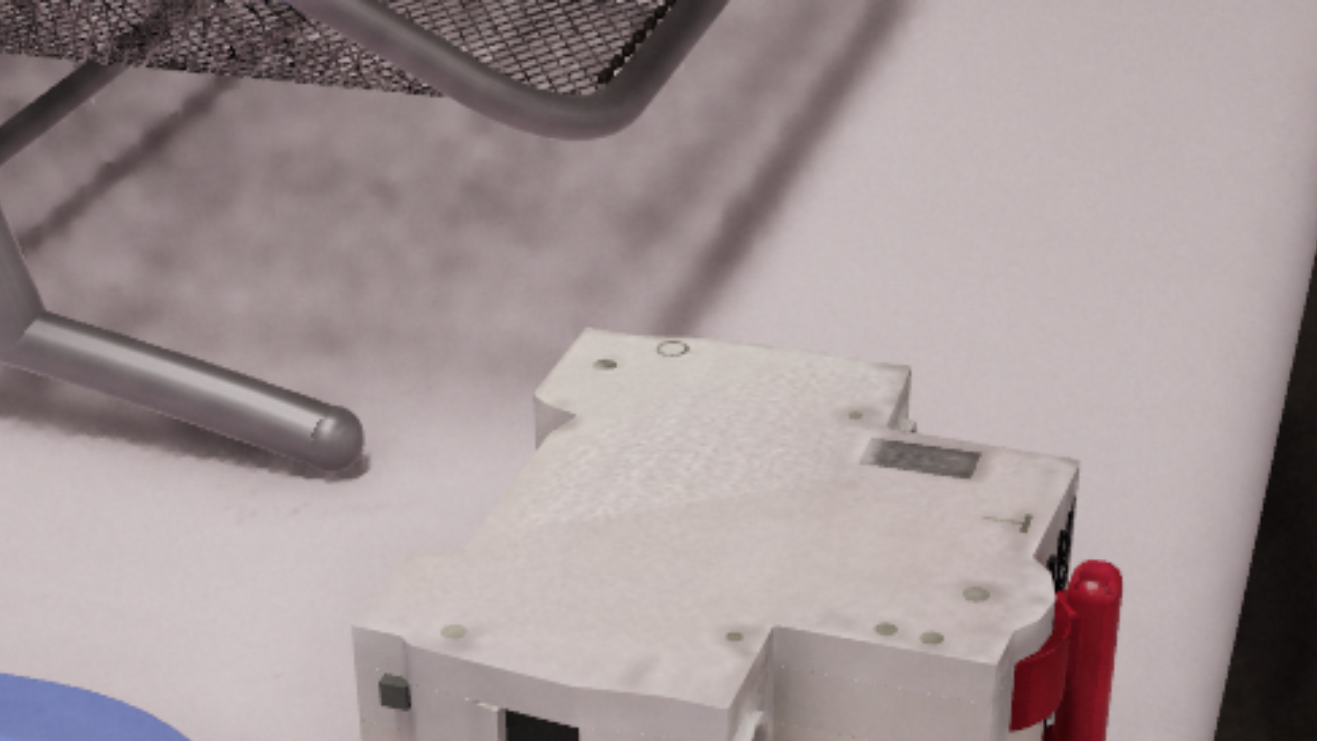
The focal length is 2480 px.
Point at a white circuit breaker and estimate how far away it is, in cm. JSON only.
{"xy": [655, 574], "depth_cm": 26.5}
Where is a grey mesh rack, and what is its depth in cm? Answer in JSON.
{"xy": [4, 288], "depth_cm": 36.2}
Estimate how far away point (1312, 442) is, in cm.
124.3
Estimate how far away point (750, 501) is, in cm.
27.6
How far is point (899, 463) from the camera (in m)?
0.281
